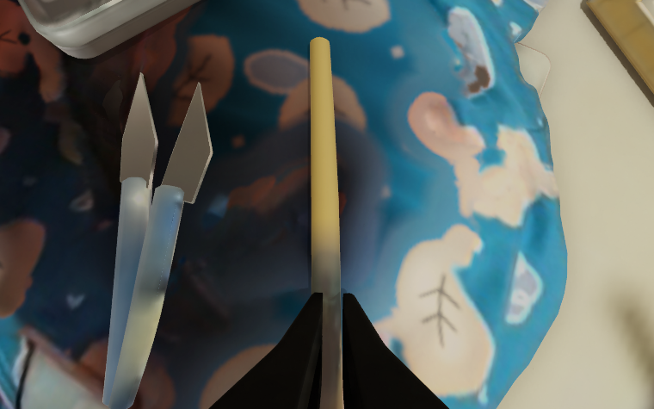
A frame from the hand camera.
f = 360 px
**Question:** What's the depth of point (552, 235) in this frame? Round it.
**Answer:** ~13 cm

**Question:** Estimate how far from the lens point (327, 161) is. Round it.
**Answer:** ~12 cm

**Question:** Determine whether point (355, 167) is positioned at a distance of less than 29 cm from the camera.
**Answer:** yes

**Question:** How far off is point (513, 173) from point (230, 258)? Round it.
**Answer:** ~10 cm

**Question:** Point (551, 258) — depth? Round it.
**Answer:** ~13 cm

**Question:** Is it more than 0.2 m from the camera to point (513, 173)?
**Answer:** no

